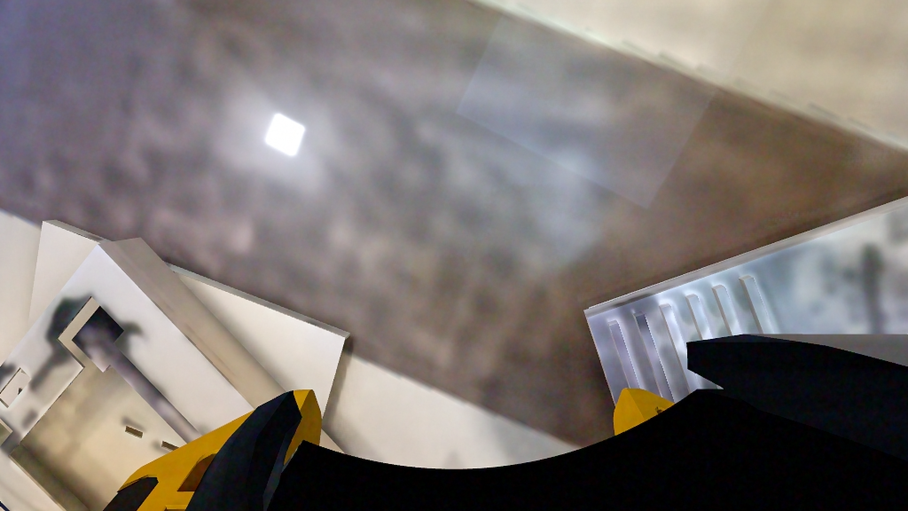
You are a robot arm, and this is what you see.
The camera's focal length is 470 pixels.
Is 6 centimetres more than the distance from the fingertips to the spot at (584, 384)?
(A) Yes
(B) No
Answer: (B)
Tell me whether the jaws would still fall short of the spot at (643, 373) once pushed 3 centimetres along their axis.
(A) No
(B) Yes
Answer: (B)
Does the end effector have to travel left to line up with the spot at (518, 364)?
(A) No
(B) Yes
Answer: (A)
What's the range from the camera to the spot at (518, 364)?
(A) 69 centimetres
(B) 37 centimetres
(C) 20 centimetres
Answer: (C)
I need to center on the spot at (643, 373). Shift left or right?
(A) right
(B) left
Answer: (A)
